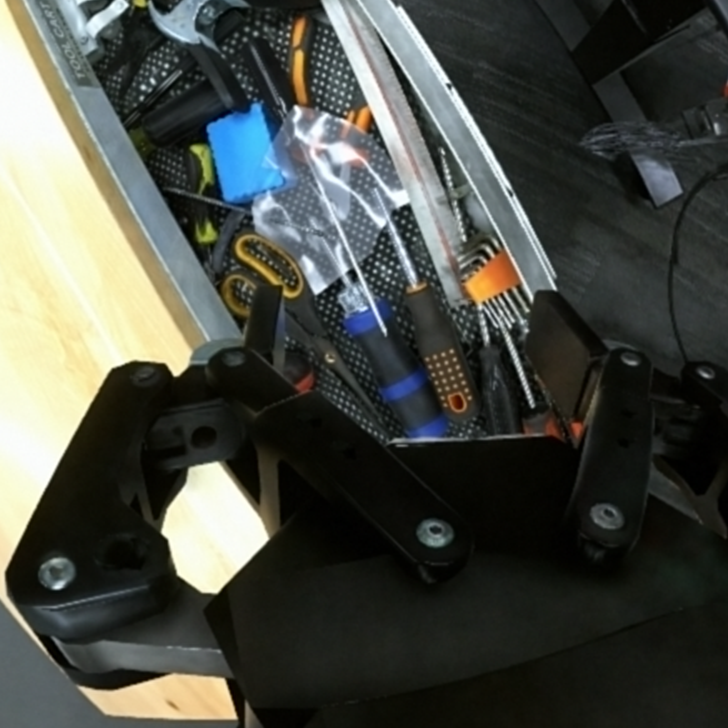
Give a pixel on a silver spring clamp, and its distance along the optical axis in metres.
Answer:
(199, 2), 0.312 metres

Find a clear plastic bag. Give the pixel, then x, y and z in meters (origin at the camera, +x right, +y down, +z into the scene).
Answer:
(357, 184), at (-0.004, -0.119, 0.351)

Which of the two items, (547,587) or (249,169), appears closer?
(547,587)

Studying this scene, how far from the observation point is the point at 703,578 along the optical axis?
2.66 inches

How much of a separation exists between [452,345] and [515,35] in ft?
2.85

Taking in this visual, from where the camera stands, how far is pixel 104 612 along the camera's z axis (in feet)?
0.20

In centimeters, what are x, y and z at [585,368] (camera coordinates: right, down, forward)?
(5.4, 0.2, 12.6)

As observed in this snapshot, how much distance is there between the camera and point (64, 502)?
0.235ft

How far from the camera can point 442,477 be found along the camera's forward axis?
87 millimetres

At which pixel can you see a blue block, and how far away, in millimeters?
(245, 175), 355 millimeters

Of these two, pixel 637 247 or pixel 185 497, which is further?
pixel 637 247

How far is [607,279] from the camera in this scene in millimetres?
1067

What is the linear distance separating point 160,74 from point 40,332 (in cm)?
22.3

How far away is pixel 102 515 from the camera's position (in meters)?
0.07

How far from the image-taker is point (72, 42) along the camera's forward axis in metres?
0.31

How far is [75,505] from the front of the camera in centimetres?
7.1

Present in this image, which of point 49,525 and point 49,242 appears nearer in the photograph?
point 49,525

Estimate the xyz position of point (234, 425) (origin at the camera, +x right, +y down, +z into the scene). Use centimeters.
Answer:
(-2.6, 1.3, 10.8)

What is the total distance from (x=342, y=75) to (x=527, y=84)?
0.78 m

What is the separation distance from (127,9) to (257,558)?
1.530 ft
